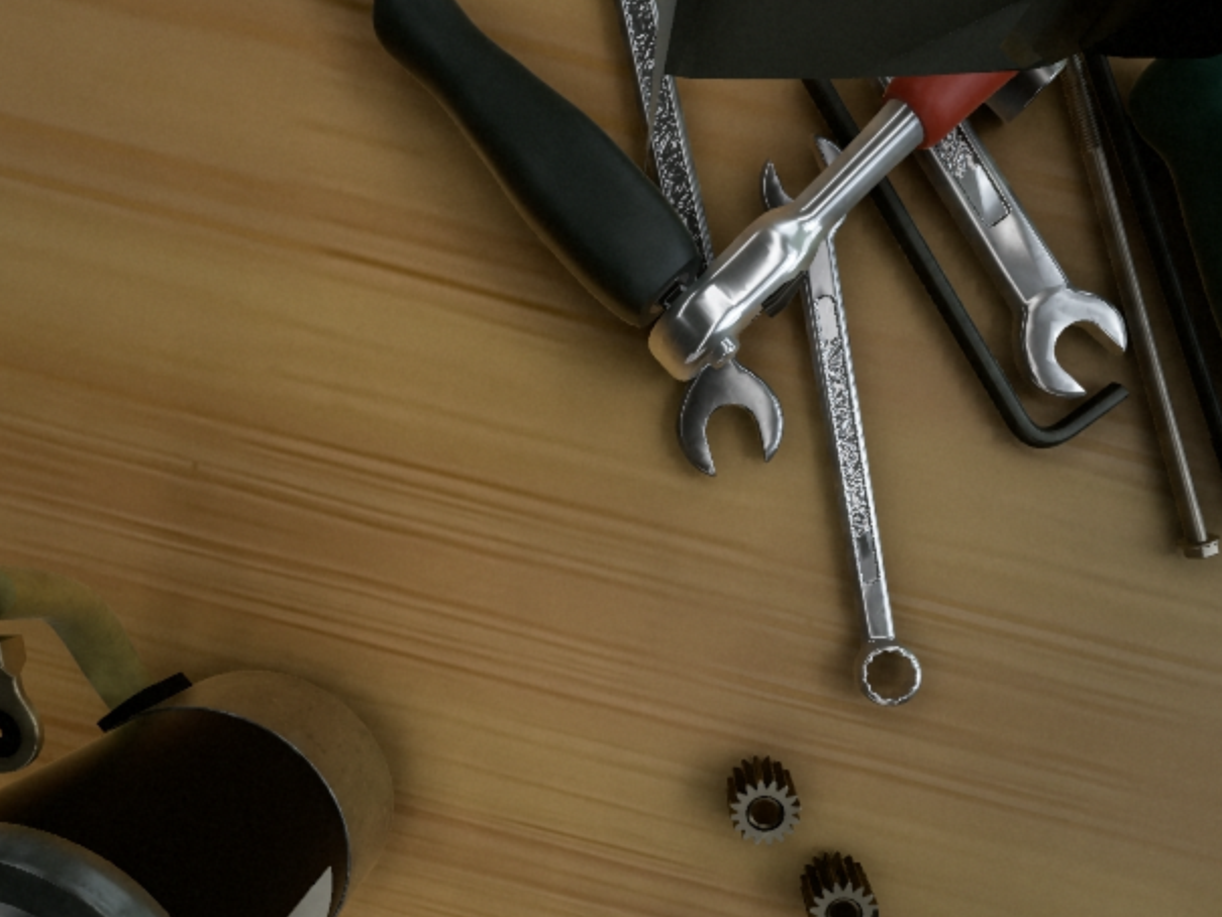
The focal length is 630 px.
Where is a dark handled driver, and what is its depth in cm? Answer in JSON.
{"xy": [483, 85], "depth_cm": 13.1}
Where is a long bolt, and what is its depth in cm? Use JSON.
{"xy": [1176, 455], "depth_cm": 15.2}
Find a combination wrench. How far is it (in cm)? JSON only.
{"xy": [869, 608], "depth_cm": 16.2}
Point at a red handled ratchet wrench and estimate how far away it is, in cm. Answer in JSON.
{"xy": [782, 241], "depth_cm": 12.9}
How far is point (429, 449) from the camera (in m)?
0.166
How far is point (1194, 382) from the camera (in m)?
0.152
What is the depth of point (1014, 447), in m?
0.160
